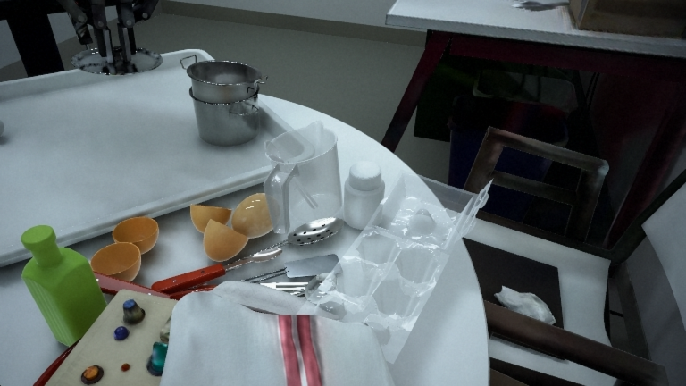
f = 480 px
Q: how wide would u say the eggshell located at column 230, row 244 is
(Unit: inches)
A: 1.6 inches
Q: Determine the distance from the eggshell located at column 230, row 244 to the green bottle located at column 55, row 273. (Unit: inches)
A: 6.2 inches
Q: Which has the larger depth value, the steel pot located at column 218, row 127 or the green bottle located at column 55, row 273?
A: the steel pot
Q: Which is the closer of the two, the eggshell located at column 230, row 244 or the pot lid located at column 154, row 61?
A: the eggshell
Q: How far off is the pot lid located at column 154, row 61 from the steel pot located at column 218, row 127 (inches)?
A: 5.0 inches
